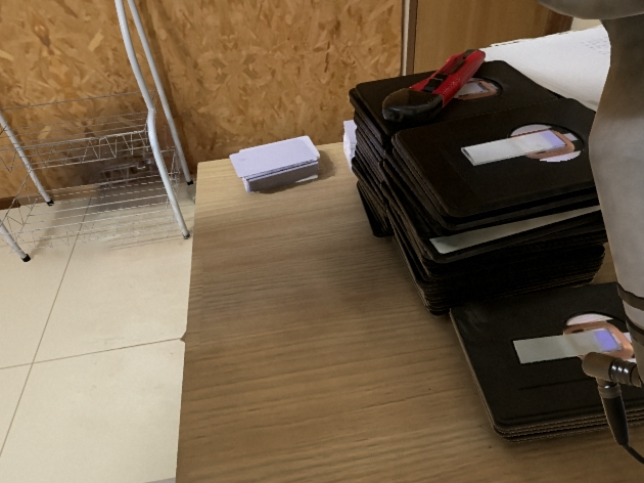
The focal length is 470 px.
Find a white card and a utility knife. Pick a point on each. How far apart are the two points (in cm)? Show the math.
White card: at (259, 164), depth ≈ 52.6 cm
Utility knife: at (449, 82), depth ≈ 39.4 cm
Difference in the image plane ≈ 18.6 cm
Depth difference = 52.6 - 39.4 = 13.2 cm
Total distance = √(difference in the image plane² + depth difference²) = √(18.6² + 13.2²) = 22.8 cm
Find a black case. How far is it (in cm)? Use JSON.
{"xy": [446, 171], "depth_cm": 31.0}
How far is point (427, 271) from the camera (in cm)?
34.0
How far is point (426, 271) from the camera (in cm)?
34.2
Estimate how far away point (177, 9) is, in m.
1.539
